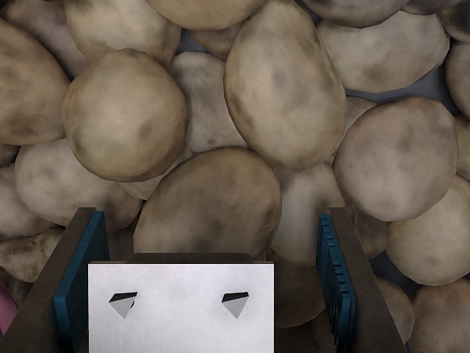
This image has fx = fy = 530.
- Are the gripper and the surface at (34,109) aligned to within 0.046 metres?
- no
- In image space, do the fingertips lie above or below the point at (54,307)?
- In the 2D image, the fingertips are above the point at (54,307).
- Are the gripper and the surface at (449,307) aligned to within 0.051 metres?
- no
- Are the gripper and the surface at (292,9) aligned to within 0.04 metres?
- no
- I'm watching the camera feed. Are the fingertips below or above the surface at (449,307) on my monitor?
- In the frame, the fingertips are above the surface at (449,307).
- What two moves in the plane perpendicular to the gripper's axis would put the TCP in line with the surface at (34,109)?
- Aligning the claw with the surface at (34,109) in the gripper's own frame takes 5.9 centimetres left and 4.2 centimetres up.
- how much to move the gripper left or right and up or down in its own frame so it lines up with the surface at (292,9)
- It's 2.7 centimetres right and 7.2 centimetres up in the gripper's frame.
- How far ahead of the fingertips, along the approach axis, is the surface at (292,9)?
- Close to 2.6 centimetres.
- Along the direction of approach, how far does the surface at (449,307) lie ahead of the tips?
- Looks like 3.6 centimetres.
